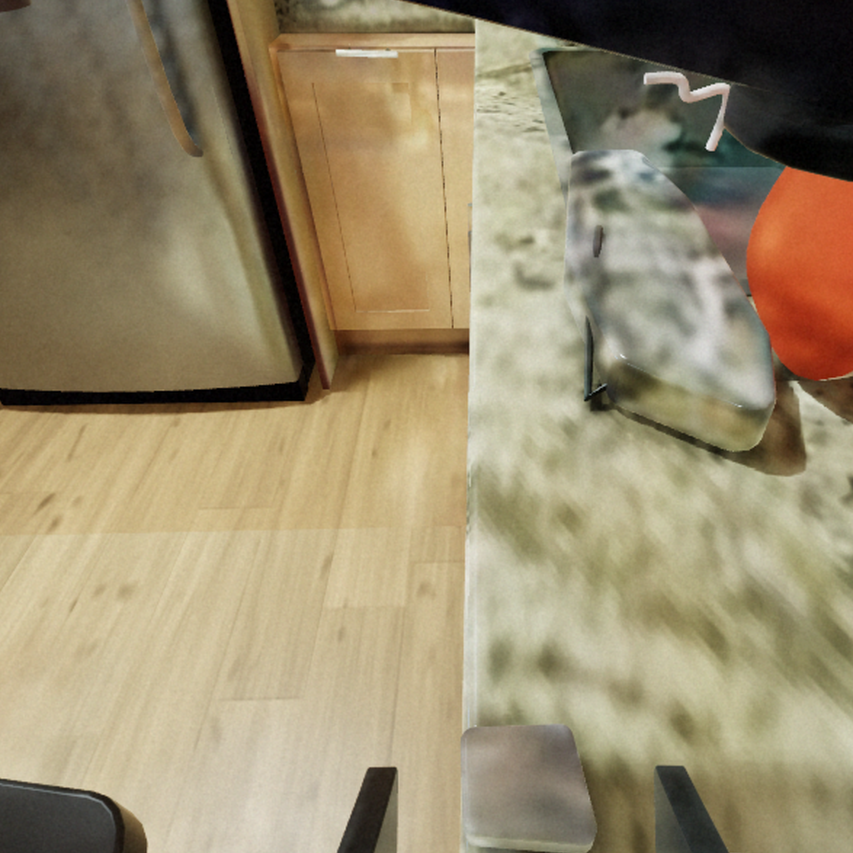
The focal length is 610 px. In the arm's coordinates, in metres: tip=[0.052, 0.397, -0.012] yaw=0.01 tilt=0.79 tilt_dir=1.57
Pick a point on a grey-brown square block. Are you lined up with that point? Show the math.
Grey-brown square block: pixel (541, 811)
Where the gripper would land, going straight down: (522, 825)
Gap right in the image ≈ 0.005 m
Gap up in the image ≈ 0.003 m
Image right, in the arm's axes = (cos(yaw), sin(yaw)) = (cos(0.01), sin(0.01)) = (1.000, 0.010)
Image up, in the arm's axes = (-sin(yaw), cos(yaw)) = (-0.010, 1.000)
Move = gap right * image right + gap up * image up = 0.005 * (1.000, 0.010) + 0.003 * (-0.010, 1.000) = (0.005, 0.003) m
Target = tip + move = (0.052, 0.397) + (0.005, 0.003) = (0.057, 0.400) m
Distance to move = sqrt(0.005^2 + 0.003^2) = 0.006 m
Lined up (within 0.02 m)? 0.006 < 0.02, so yes
